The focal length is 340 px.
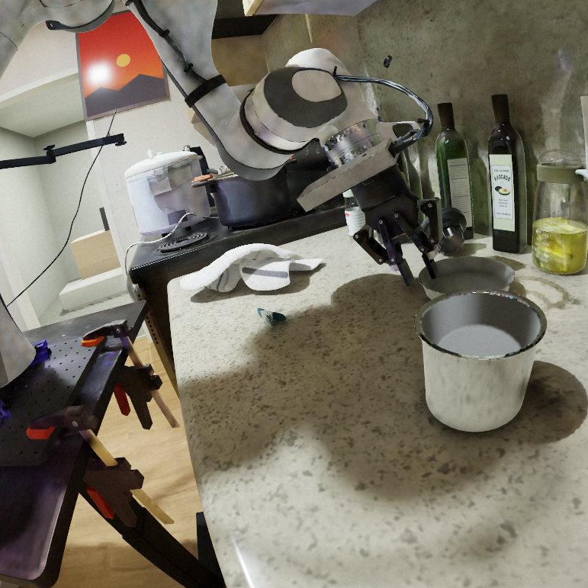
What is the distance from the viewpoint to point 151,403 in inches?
68.56

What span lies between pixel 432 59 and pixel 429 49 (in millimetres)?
26

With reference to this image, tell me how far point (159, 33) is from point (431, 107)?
56.6 cm

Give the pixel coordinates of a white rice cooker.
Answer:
[159,200]

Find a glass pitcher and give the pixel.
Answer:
(558, 231)

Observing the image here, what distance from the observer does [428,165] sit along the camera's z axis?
69.1cm

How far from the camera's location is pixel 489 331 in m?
0.269

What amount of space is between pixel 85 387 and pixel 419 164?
2.606 feet

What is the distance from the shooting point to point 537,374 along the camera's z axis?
251mm

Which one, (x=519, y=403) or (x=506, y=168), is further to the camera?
(x=506, y=168)

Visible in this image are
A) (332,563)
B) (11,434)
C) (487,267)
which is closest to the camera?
(332,563)

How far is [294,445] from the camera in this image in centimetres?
26.1

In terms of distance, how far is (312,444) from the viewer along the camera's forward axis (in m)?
0.259

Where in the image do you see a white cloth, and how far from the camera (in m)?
[274,274], 0.557 m

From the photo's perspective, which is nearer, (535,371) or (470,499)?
(470,499)

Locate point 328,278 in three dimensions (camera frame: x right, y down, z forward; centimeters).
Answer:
(5.8, -2.6, 57.6)

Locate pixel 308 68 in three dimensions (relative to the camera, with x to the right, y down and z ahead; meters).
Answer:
(0.013, -0.254, 0.325)

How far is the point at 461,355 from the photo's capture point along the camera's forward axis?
0.195 meters

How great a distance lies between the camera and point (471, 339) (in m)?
0.281

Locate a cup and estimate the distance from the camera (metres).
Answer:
(473, 338), 0.280 metres

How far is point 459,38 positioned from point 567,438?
66.4 centimetres

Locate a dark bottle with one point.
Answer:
[507,149]
